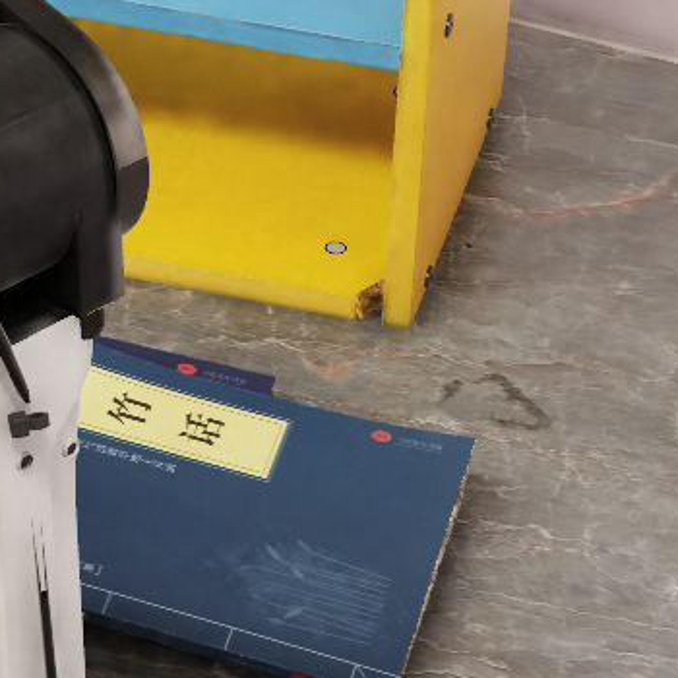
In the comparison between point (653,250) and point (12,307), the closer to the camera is point (12,307).
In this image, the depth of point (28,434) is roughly 77.2 cm.
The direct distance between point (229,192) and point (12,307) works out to 62.6 cm.
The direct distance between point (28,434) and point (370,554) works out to 43.2 cm.
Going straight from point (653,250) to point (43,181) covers 69.6 cm.
